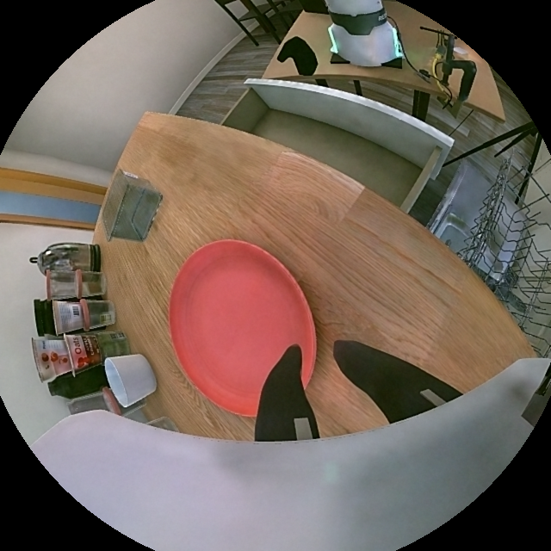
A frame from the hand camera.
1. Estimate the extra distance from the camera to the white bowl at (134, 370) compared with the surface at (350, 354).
0.177 meters
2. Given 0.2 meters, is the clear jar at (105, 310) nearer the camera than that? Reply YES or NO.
NO
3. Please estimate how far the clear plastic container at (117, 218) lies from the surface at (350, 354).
0.352 meters
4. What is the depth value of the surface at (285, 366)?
0.098 meters
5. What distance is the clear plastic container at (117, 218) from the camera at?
0.250 meters
